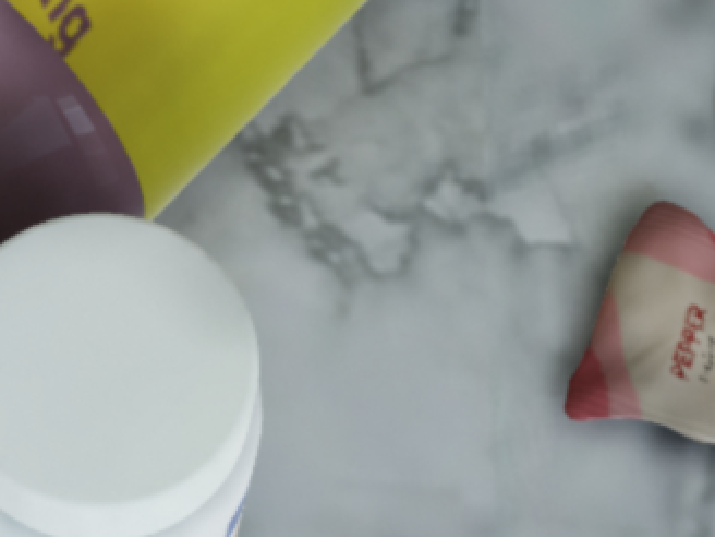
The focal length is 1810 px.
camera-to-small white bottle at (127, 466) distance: 25.6 cm
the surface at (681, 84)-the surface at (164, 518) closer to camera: the surface at (164, 518)
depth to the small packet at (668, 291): 37.5 cm
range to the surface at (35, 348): 26.1 cm
